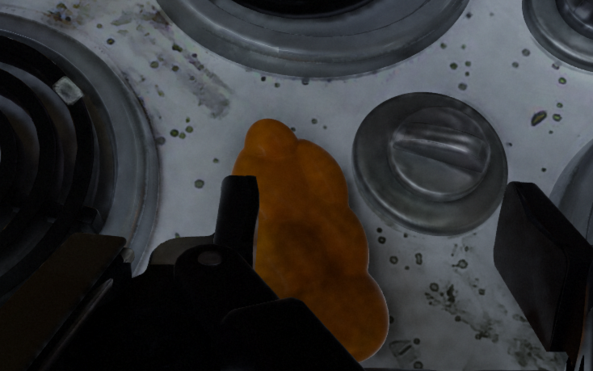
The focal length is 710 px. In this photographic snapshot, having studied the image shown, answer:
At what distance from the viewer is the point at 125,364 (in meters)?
0.115

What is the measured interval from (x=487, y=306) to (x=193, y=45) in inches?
5.43

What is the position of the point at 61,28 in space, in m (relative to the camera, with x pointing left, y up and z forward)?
(0.086, 0.057, 0.262)

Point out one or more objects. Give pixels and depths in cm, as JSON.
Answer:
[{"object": "hob knob", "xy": [456, 166], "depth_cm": 23.5}]

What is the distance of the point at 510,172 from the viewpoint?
24.8cm

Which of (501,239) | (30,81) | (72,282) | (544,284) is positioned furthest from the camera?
(30,81)

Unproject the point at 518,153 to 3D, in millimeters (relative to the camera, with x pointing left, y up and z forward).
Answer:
(-78, 11, 251)

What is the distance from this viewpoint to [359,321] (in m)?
0.199

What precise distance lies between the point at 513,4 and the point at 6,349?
24.2 cm

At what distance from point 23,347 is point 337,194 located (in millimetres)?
139

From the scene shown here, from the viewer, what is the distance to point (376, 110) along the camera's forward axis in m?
0.250

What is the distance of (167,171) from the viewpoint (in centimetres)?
24.1

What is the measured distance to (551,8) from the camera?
27.1cm

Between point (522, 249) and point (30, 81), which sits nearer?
point (522, 249)

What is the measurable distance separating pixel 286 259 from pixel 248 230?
2.70 inches

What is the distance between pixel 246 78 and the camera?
0.257 metres

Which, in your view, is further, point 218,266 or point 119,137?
point 119,137

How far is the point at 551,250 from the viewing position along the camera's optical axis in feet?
0.458
